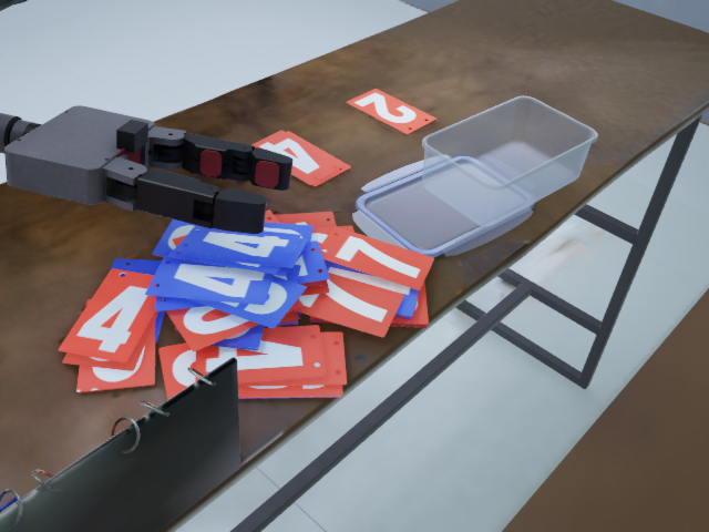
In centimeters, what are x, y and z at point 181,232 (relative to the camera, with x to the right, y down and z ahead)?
(-23.0, -4.5, 97.9)

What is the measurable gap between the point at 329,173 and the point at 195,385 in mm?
575

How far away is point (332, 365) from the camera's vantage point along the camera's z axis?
817mm

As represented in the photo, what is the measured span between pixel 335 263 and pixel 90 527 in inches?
17.86

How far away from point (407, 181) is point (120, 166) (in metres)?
0.431

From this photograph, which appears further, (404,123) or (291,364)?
(404,123)

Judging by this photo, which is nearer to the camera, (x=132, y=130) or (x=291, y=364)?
(x=291, y=364)

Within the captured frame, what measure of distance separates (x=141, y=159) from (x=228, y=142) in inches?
4.37

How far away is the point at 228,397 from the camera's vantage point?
62.9cm

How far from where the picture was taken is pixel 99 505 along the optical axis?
1.865ft

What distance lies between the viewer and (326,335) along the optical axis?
0.850m

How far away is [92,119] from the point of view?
93.5cm

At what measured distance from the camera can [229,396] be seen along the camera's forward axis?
63.0 centimetres

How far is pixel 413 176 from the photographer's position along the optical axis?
1.104 metres

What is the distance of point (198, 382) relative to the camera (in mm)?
587

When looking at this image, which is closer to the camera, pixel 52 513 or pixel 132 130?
pixel 52 513

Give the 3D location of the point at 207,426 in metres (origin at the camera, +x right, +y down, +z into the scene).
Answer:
(-0.125, 0.136, 0.628)

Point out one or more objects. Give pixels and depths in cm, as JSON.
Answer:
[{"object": "flip scoreboard", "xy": [126, 493], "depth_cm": 58.9}, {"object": "clear plastic container", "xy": [533, 164], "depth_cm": 114.0}, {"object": "red card", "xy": [419, 264], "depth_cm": 94.4}]
